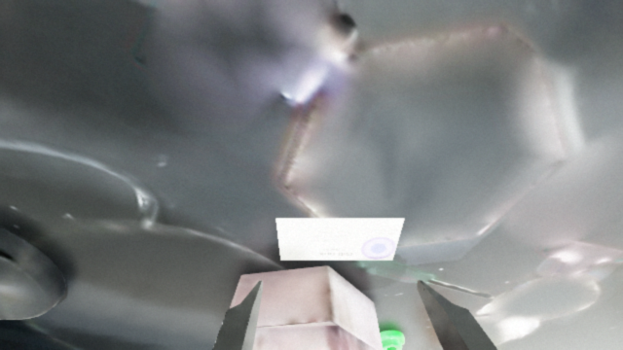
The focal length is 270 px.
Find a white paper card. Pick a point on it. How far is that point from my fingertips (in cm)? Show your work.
Where the fingertips would meet: pixel (339, 275), depth: about 18.1 cm
White paper card: pixel (353, 239), depth: about 20.3 cm
Forward = object depth - fingertip depth = 20.3 - 18.1 = 2.2 cm
Right of the fingertips: about 1.4 cm
Down from the fingertips: about -1.9 cm
Straight-line distance = sqrt(forward^2 + right^2 + down^2) = sqrt(2.2^2 + 1.4^2 + (-1.9)^2) = 3.2 cm
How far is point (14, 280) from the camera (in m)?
0.21
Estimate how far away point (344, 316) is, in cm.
20.4
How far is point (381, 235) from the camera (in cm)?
20.1
